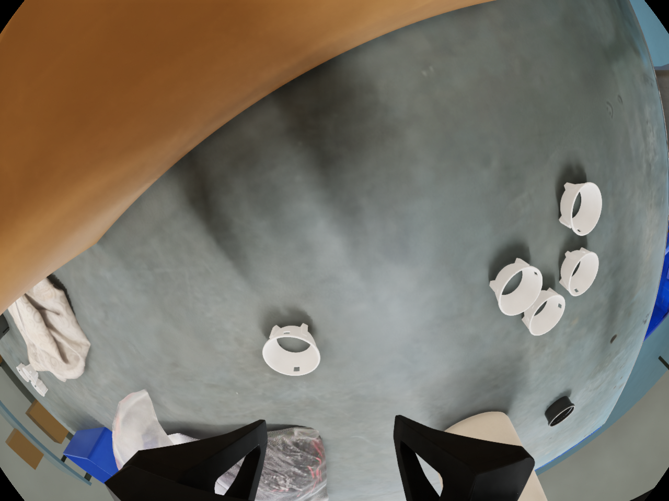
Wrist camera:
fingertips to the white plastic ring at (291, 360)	Left: 2.9 centimeters; up: 0.9 centimeters; forward: 7.3 centimeters.
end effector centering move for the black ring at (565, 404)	Right: 31.6 centimeters; down: 12.0 centimeters.
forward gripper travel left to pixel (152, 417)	9.6 centimeters.
